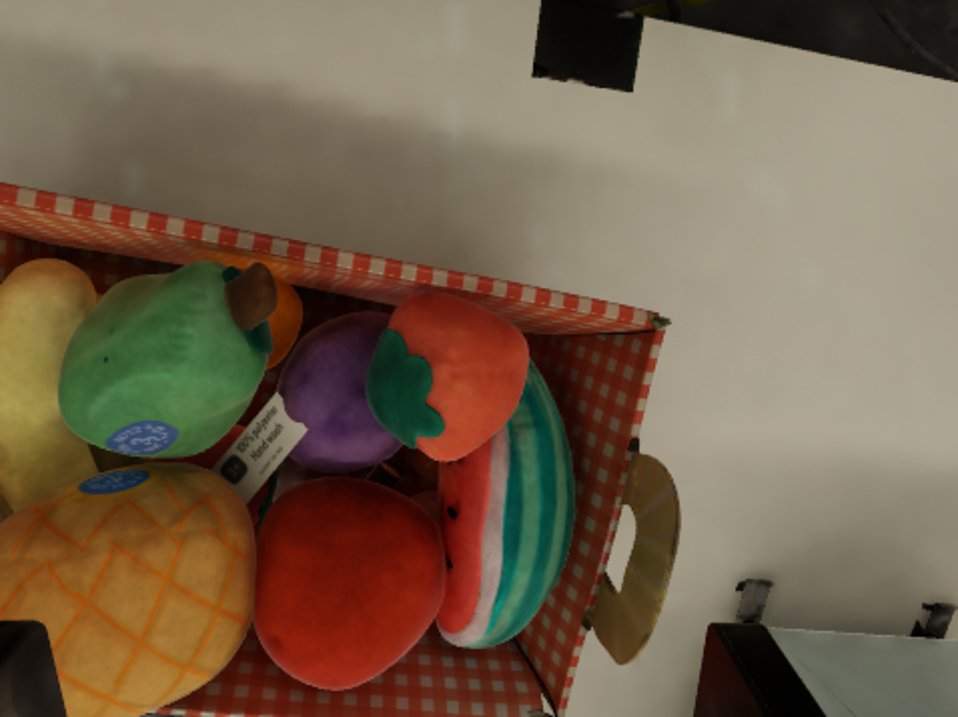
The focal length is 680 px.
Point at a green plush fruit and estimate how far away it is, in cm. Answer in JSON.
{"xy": [153, 329], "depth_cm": 20.1}
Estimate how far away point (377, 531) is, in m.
0.246
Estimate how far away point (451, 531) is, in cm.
26.3
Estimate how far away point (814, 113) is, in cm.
33.9
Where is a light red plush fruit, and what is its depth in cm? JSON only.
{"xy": [482, 359], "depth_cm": 21.4}
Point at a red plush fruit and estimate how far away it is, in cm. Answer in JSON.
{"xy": [331, 575], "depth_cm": 23.5}
